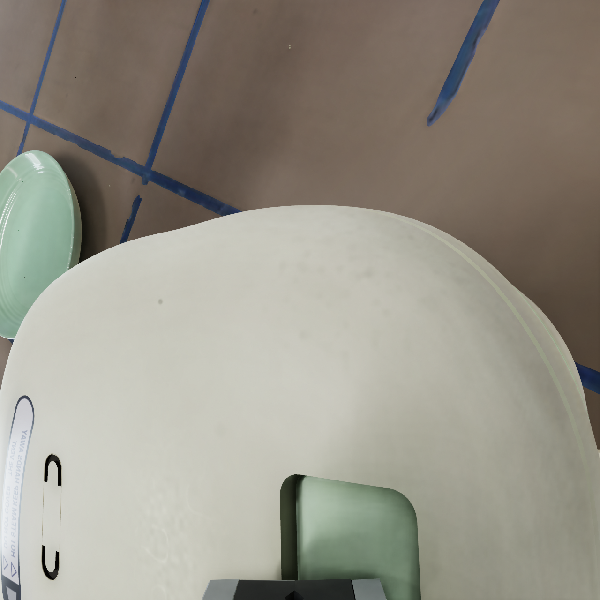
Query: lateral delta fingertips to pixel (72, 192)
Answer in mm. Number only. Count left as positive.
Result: 222
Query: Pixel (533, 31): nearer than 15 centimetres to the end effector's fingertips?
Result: No.
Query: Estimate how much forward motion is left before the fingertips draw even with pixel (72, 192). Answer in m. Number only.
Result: 0.329
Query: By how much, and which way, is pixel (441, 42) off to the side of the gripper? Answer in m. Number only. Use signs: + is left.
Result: -0.086
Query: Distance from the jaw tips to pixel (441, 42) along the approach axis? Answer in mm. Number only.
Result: 172
